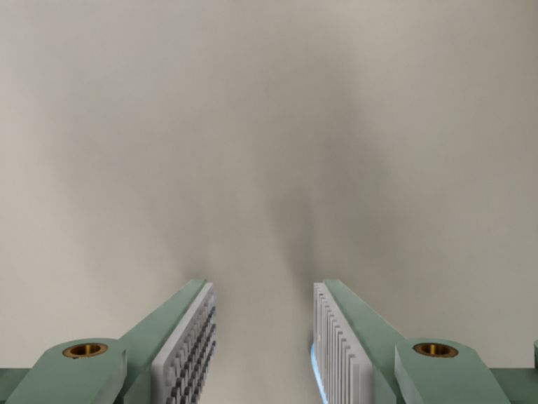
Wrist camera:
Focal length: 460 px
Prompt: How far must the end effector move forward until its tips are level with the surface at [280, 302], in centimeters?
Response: About 3.2 cm.

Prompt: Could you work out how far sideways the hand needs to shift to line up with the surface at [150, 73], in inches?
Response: It comes to 1.6 in to the left.

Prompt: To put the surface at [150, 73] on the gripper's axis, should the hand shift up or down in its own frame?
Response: In the tool frame, pointing straight at the surface at [150, 73] requires the gripper to move up.

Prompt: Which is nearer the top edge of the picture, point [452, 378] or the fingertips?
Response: The fingertips are nearer the top of the picture than point [452, 378].

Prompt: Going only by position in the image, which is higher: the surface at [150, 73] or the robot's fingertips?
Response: In the image, the surface at [150, 73] appears higher than the robot's fingertips.

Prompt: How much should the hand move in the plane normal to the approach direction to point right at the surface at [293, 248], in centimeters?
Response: To line the gripper up with the surface at [293, 248] in its own frame, it should move 1.0 cm to the right and 1.7 cm up.

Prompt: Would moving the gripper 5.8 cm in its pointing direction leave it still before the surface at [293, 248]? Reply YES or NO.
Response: NO

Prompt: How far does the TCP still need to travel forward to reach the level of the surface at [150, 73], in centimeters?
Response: 2.9 cm ahead.

